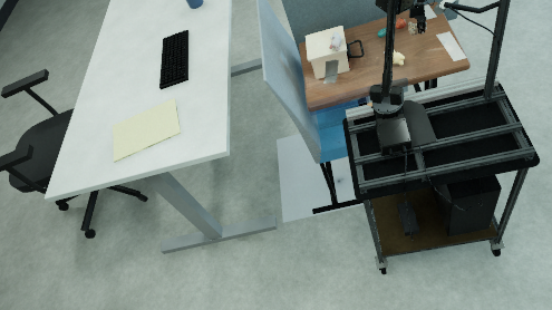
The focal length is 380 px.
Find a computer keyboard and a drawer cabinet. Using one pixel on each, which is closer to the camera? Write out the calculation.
Computer keyboard: at (175, 58), depth ~ 167.0 cm
Drawer cabinet: at (332, 63), depth ~ 141.4 cm
Comparison: 141.4 < 167.0
Closer: drawer cabinet
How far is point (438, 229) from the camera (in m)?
1.552
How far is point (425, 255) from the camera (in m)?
1.678
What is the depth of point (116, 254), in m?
2.146
